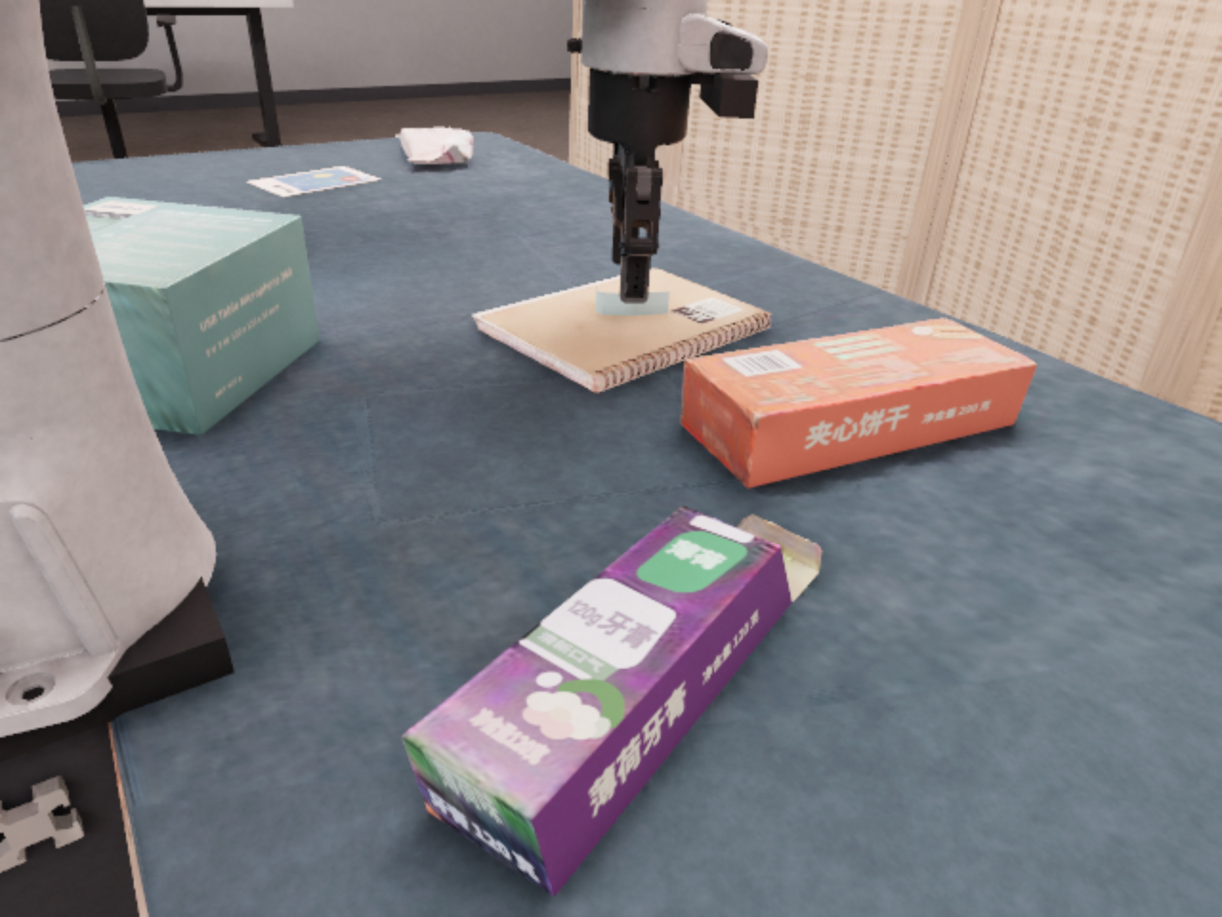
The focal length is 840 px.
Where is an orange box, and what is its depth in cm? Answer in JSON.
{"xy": [863, 375], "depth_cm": 55.0}
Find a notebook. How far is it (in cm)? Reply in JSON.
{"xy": [697, 321], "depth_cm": 71.7}
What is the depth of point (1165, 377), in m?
1.102
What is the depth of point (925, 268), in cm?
151.9
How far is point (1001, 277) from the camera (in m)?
1.354
